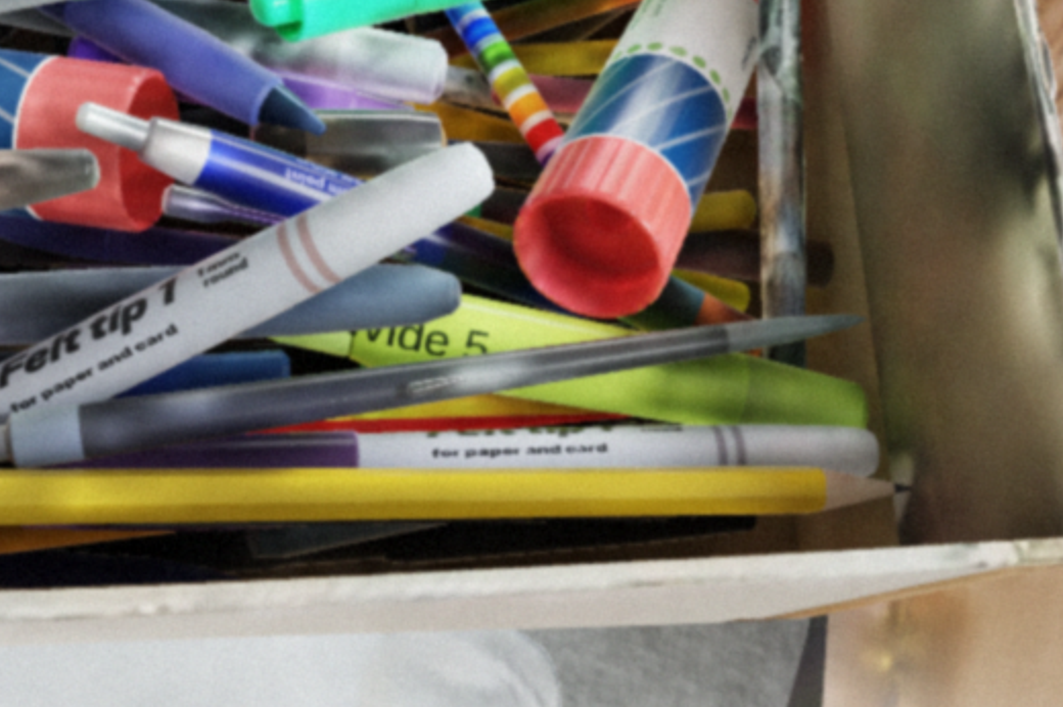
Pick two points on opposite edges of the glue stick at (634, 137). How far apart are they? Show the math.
Actual span ≈ 2.5 cm
Endpoints: (576, 112), (710, 169)
Span in pixels = √((710 − 576)² + (169 − 112)²) = 146 px
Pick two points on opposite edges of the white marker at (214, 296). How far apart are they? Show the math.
Actual span ≈ 1.2 cm
Endpoints: (198, 263), (234, 336)
Span in pixels = √((234 − 198)² + (336 − 263)²) = 81 px
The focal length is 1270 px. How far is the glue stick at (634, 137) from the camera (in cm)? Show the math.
Depth = focal length × actual span / span in pixels = 1270 × 2.5 / 146 = 21.7 cm
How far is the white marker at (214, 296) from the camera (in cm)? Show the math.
Depth = focal length × actual span / span in pixels = 1270 × 1.2 / 81 = 18.8 cm
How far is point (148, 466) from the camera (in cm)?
18.5
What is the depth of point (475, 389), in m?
0.198
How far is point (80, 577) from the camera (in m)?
0.210
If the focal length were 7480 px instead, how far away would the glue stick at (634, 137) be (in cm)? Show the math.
Depth = focal length × actual span / span in pixels = 7480 × 2.5 / 146 = 128.1 cm
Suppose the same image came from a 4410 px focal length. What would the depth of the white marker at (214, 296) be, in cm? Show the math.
Depth = focal length × actual span / span in pixels = 4410 × 1.2 / 81 = 65.3 cm
